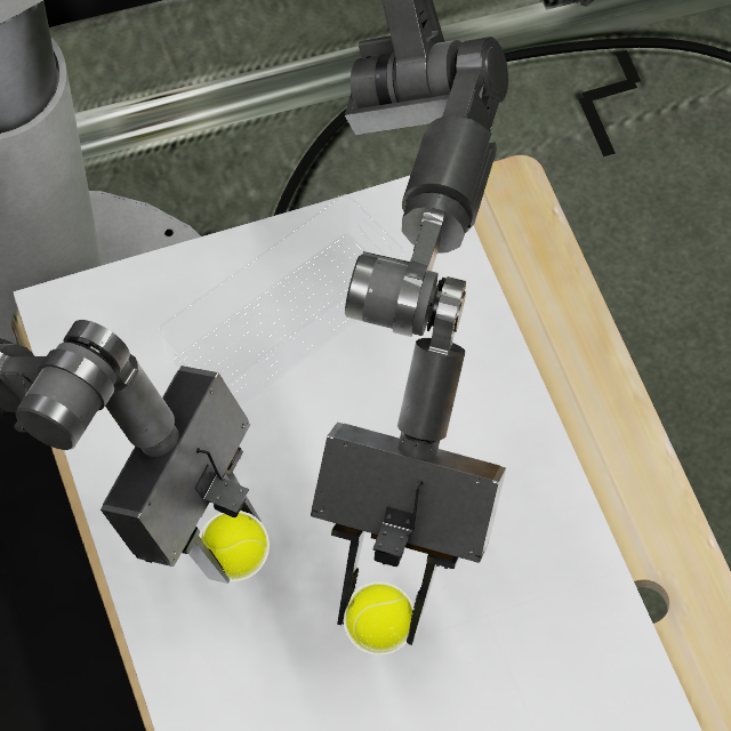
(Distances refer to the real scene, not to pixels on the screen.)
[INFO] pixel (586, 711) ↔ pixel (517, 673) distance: 0.08 m
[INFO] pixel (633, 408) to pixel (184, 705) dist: 0.56 m
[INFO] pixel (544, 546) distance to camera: 2.69 m
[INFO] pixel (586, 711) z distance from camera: 2.60 m
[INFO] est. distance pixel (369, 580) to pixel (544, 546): 0.18 m
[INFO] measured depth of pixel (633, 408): 2.78 m
